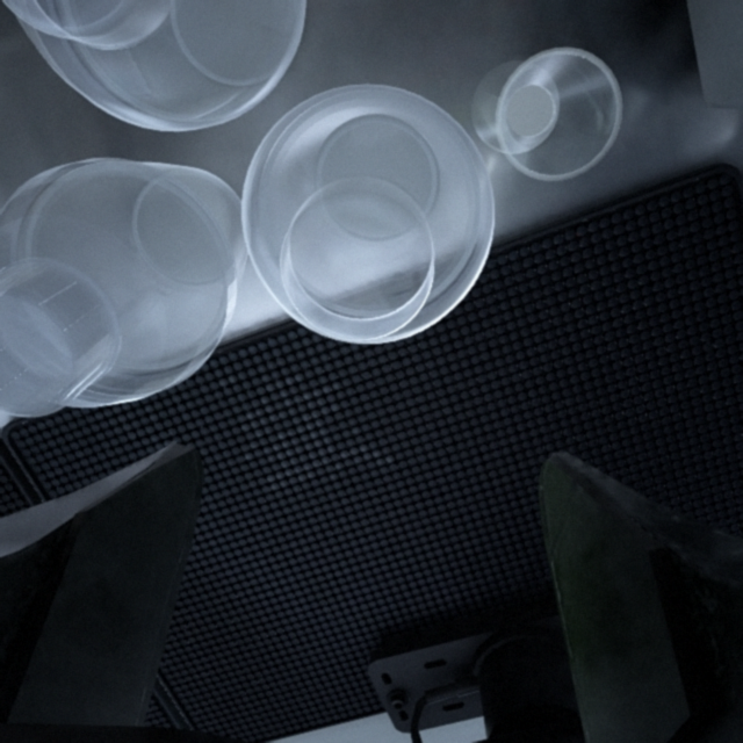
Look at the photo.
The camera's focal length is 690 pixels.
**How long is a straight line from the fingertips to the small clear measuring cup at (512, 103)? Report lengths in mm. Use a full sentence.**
The small clear measuring cup at (512, 103) sits 220 millimeters from the gripper's fingertips.

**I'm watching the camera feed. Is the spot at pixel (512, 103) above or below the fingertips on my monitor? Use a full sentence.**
The spot at pixel (512, 103) appears above the fingertips in the picture.

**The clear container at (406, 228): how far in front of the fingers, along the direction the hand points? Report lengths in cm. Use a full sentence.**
In the pointing direction, the distance still to close between the jaws and the clear container at (406, 228) is 6.5 centimeters.

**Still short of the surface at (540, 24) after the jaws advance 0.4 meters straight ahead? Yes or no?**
no

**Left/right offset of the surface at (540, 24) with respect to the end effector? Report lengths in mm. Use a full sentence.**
The TCP must translate sideways to align with the surface at (540, 24), by 77 millimeters right.

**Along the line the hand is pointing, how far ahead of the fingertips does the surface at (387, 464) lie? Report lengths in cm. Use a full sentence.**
In the pointing direction, the distance still to close between the jaws and the surface at (387, 464) is 16.1 centimeters.

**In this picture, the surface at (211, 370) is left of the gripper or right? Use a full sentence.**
To center on the surface at (211, 370), the arm must translate left.

